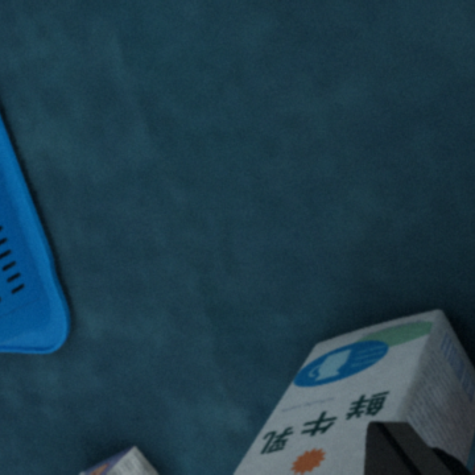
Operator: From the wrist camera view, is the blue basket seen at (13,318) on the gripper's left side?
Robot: yep
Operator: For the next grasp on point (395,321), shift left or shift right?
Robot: right
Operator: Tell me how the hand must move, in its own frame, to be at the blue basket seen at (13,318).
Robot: 3.3 inches to the left, 1.7 inches down, 10.1 inches forward
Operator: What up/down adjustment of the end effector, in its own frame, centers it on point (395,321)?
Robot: 0.6 inches down
